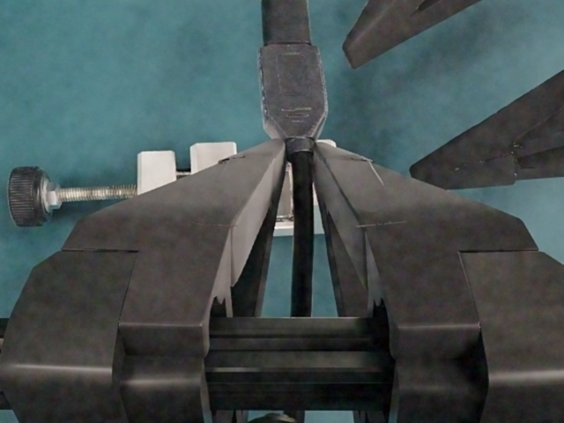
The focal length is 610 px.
how far forward along the gripper's pointing direction is the white block clamp at (39, 202) relative to the finger tips
=> 0.6cm.
